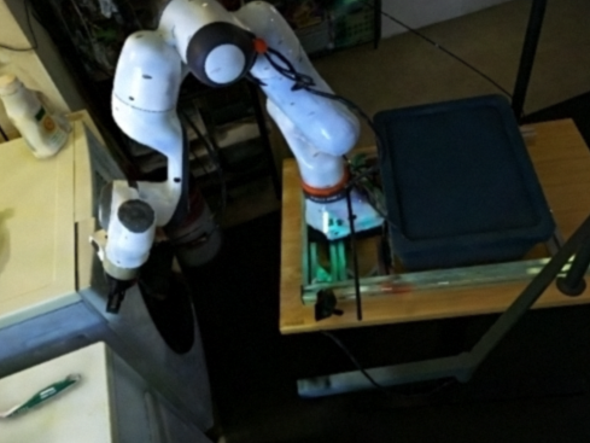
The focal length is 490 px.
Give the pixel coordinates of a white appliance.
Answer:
(169, 435)

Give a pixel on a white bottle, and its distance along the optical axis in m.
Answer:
(36, 111), 1.373 m

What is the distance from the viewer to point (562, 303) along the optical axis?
113.1cm

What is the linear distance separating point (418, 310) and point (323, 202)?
0.355 m

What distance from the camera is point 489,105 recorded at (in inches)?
52.46

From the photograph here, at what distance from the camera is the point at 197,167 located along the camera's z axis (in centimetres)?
228.4

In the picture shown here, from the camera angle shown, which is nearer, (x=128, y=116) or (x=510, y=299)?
(x=128, y=116)

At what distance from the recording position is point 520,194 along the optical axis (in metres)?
1.155

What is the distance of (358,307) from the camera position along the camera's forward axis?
3.576ft

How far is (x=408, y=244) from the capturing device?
112.5 cm

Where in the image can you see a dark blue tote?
[462,159]

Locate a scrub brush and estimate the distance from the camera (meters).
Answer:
(45,394), 1.020 meters

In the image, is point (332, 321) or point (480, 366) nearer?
point (332, 321)

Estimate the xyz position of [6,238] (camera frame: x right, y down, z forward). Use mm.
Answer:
(-726, 43, 1257)

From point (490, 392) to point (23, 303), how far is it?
4.775 feet

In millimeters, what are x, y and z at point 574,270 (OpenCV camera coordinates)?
(632, 112, 1077)

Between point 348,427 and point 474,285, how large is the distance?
87.2 centimetres

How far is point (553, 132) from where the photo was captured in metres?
1.467

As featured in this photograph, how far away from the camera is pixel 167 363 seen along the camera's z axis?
1424 mm

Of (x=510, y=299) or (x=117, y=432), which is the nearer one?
(x=117, y=432)

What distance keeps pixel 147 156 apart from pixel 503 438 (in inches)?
69.87
